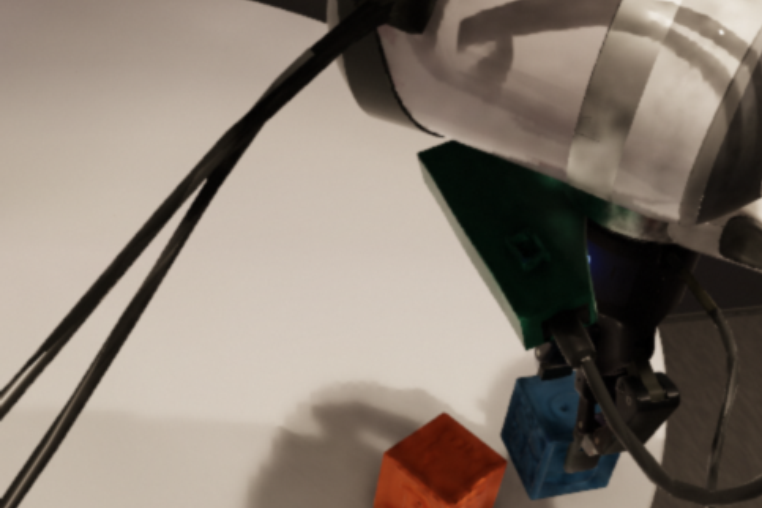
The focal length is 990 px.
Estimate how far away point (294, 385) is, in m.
0.683
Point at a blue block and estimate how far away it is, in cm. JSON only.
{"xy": [534, 403], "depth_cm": 59.4}
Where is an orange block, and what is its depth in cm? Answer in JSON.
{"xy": [459, 489], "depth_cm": 57.5}
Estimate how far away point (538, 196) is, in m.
0.477
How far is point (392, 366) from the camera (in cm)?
71.7
